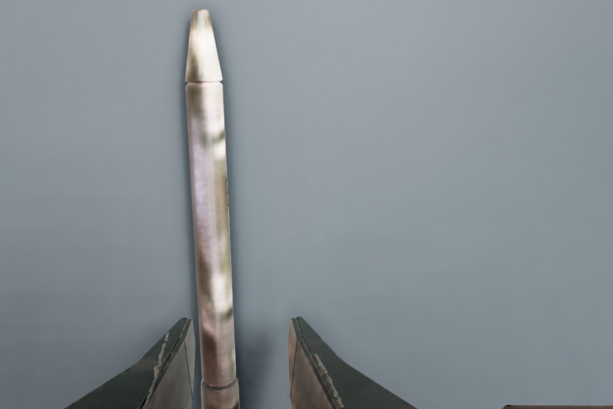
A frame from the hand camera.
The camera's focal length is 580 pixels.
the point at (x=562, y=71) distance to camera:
156 mm.
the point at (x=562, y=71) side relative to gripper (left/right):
Right.
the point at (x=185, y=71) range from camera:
151 mm.
